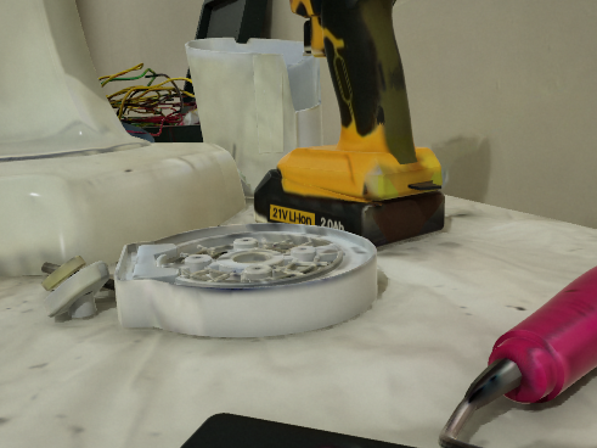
Operator: How far does pixel (585,106) lie from the point of view of this shot? A rough figure will do.
Robot: 45 centimetres
Operator: So which is further, pixel (6,186) or the white round motor grille at pixel (247,297)?
Robot: pixel (6,186)
Operator: What's the camera-distance offset of the tangled wires at pixel (152,119) beyond pixel (547,113)? A rough figure will do.
Robot: 47 centimetres
Operator: Between pixel (186,38) and pixel (455,359), which is nearer the lens?
Robot: pixel (455,359)
